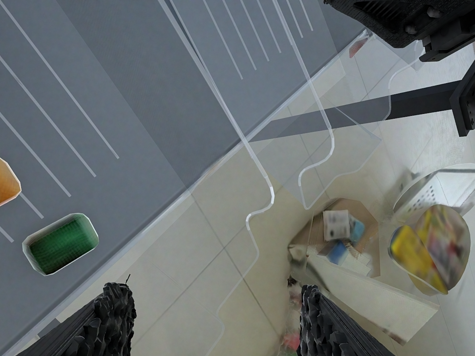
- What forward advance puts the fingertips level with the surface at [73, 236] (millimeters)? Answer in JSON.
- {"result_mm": 98}
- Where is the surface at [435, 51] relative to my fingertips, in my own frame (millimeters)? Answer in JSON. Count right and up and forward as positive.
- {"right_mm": 156, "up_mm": 41, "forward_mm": 216}
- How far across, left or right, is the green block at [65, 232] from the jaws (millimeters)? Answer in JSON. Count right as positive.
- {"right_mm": -87}
